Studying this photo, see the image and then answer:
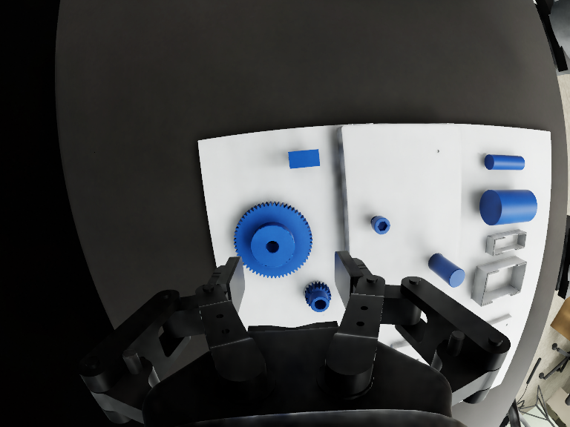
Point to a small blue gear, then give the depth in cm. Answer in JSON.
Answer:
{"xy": [316, 298], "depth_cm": 20.7}

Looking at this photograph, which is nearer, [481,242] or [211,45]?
[211,45]

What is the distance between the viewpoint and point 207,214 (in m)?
0.222

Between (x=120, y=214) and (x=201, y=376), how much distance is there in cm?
21.2

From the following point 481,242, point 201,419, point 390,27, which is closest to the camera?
point 201,419

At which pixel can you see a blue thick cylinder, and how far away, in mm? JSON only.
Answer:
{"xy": [498, 212], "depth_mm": 185}

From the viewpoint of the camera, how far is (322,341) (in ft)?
0.251

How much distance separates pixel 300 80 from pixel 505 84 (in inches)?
8.71

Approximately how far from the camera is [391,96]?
201mm

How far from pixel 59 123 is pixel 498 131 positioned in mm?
447

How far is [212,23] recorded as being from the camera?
187mm

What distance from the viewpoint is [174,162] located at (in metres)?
0.213

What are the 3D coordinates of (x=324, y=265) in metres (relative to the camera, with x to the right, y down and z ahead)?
(0.034, 0.044, 0.224)

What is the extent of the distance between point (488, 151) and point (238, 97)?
236 millimetres

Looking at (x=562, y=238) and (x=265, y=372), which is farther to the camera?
(x=562, y=238)

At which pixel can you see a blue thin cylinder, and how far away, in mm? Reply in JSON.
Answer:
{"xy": [512, 161], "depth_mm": 190}

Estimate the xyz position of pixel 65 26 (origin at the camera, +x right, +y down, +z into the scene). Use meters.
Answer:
(-0.247, -0.211, 0.178)

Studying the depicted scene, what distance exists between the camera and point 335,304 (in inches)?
9.15

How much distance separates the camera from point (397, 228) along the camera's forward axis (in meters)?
0.204

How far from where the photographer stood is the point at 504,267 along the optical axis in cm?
21.0
